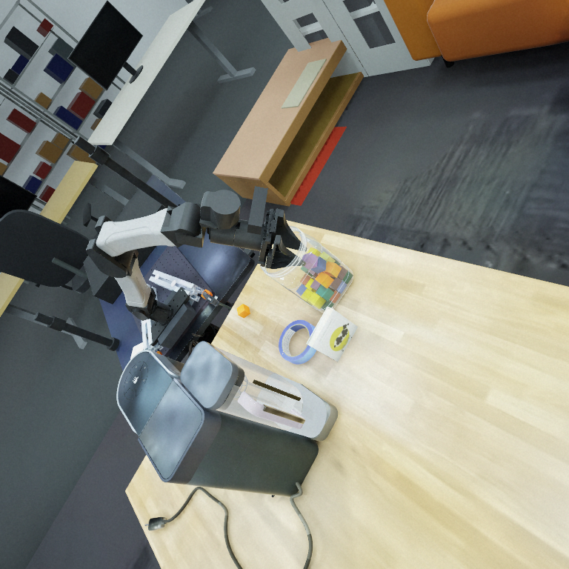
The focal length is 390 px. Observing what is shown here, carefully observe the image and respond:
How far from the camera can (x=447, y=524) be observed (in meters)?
0.595

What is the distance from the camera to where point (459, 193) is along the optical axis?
1717 mm

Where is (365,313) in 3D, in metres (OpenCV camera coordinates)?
(0.178, 0.064, 0.855)

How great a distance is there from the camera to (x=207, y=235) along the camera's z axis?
1.429m

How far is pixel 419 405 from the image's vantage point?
698mm

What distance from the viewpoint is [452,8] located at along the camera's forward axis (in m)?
1.622

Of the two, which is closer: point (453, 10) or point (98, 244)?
point (98, 244)

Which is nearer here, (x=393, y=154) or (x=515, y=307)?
(x=515, y=307)

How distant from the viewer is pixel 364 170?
217.2cm

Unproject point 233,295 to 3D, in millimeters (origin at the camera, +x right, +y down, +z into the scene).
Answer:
(-321, 72, 2430)

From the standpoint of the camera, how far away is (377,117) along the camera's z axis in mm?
2302

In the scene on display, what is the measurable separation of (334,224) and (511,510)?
1.710m

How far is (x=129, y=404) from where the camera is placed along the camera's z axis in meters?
0.722

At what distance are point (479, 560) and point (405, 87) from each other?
2330 mm

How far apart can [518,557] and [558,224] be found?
1.244 meters

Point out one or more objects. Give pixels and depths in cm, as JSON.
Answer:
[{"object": "small white book", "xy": [327, 330], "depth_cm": 79.6}, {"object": "power cord", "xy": [152, 521], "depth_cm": 95.9}, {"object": "blue tape roll", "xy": [304, 355], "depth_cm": 88.1}, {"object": "clear water tank", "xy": [293, 416], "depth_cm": 63.2}, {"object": "water tank lid", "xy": [213, 367], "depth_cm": 61.9}]

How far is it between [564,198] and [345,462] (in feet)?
4.310

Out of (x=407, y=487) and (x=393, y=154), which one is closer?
(x=407, y=487)
